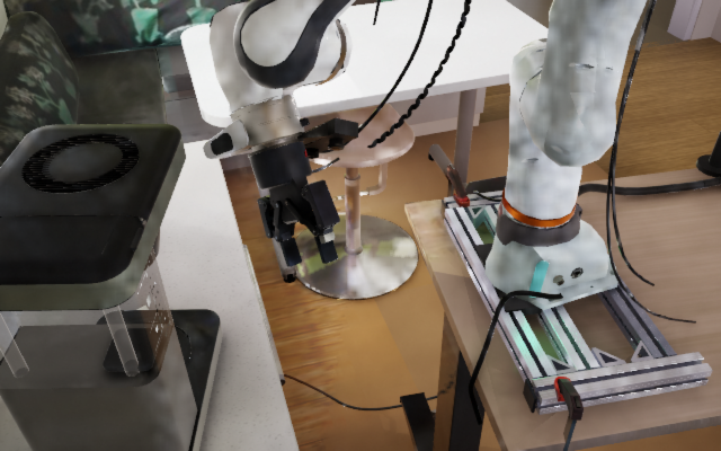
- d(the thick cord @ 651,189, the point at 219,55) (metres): 1.0
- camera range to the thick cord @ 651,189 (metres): 1.4
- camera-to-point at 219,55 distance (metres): 0.8
